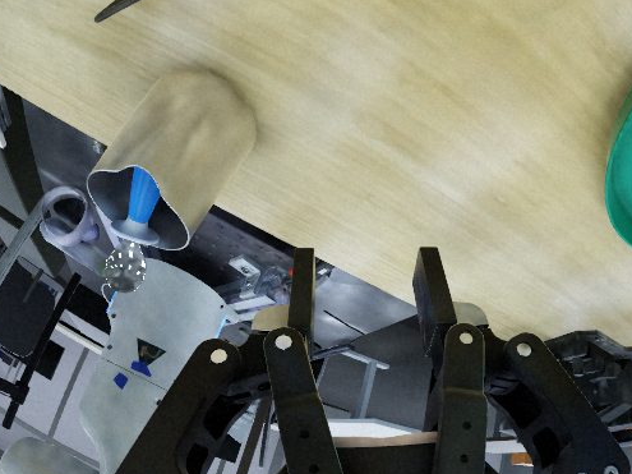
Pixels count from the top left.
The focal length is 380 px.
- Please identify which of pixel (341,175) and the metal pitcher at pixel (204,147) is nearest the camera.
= metal pitcher at pixel (204,147)
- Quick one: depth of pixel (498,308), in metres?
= 0.335
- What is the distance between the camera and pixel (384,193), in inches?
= 9.9
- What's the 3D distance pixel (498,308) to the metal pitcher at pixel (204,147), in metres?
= 0.302
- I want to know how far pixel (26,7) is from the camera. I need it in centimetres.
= 18.1
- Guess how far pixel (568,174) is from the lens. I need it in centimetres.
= 18.8
